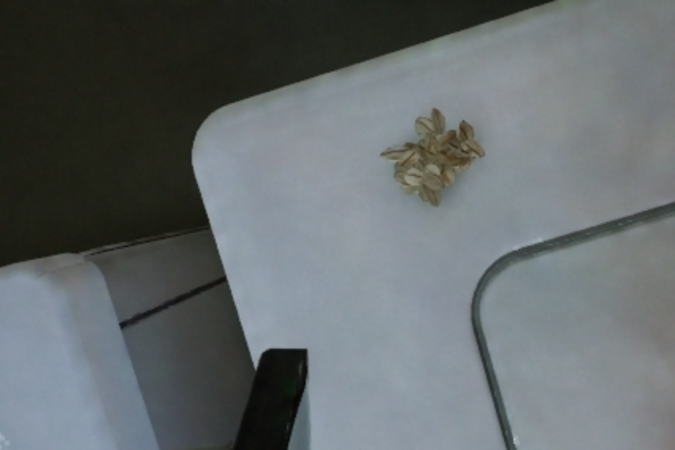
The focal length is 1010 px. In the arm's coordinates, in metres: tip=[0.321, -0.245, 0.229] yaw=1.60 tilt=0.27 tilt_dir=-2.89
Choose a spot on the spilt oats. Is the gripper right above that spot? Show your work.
Spilt oats: at (439, 162)
Going straight down, the gripper lands at: (500, 261)
Error right in the image ~ -0.024 m
Error up in the image ~ 0.038 m
Image right, in the arm's axes = (cos(yaw), sin(yaw)) = (cos(1.60), sin(1.60)) = (-0.029, 1.000)
Image up, in the arm's axes = (-sin(yaw), cos(yaw)) = (-1.000, -0.029)
Move = error right * image right + error up * image up = -0.024 * (-0.029, 1.000) + 0.038 * (-1.000, -0.029) = (-0.037, -0.025) m
New position = tip + move = (0.321, -0.245) + (-0.037, -0.025) = (0.284, -0.270) m
Length of the move = sqrt((-0.037)**2 + (-0.025)**2) = 0.045 m
Lined up (within 0.02 m)? 0.045 >= 0.02, so no
